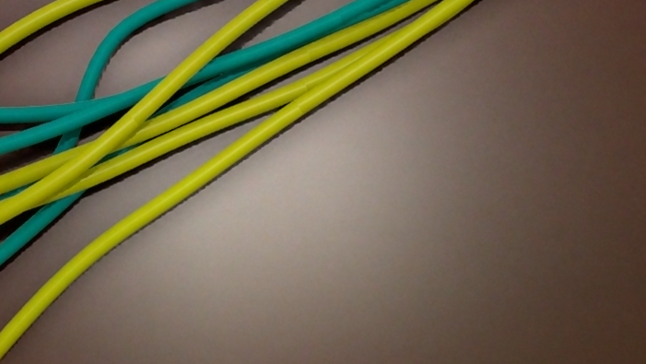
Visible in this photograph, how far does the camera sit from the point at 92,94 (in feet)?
0.429

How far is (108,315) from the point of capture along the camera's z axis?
130 mm

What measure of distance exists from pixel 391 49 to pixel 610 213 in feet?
0.141

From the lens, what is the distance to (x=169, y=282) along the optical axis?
0.432 ft

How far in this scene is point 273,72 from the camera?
132 millimetres

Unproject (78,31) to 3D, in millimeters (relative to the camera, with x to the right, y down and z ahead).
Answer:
(-37, -23, 133)

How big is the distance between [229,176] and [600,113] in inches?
2.32

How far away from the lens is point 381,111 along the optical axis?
0.455 feet

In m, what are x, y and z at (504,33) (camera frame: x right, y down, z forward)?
(0.028, -0.023, 0.143)

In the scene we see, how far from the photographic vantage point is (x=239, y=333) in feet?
0.434

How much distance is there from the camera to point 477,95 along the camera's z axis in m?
0.141

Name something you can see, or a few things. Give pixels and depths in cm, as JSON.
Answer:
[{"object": "yellow wire", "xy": [272, 125], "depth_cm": 13.1}]

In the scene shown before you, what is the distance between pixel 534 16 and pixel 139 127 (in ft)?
0.212

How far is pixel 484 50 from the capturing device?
14.2 centimetres
